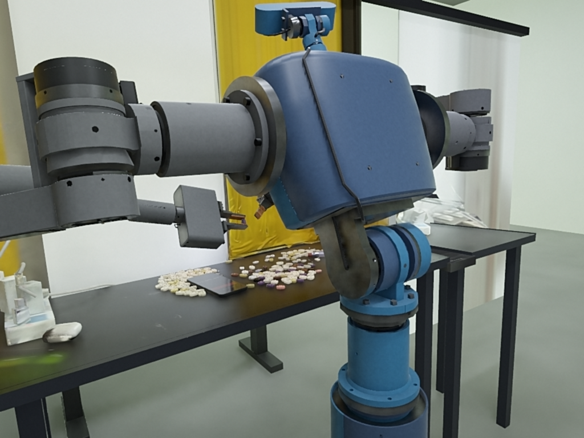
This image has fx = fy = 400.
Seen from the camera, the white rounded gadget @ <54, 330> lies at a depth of 28 inches.
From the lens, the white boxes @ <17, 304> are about 28 inches away.
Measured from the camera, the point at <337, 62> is 23 inches away.
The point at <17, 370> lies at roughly 24 inches from the camera.
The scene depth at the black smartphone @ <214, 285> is 37 inches.
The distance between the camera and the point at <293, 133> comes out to 22 inches.
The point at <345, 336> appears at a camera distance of 90 inches.
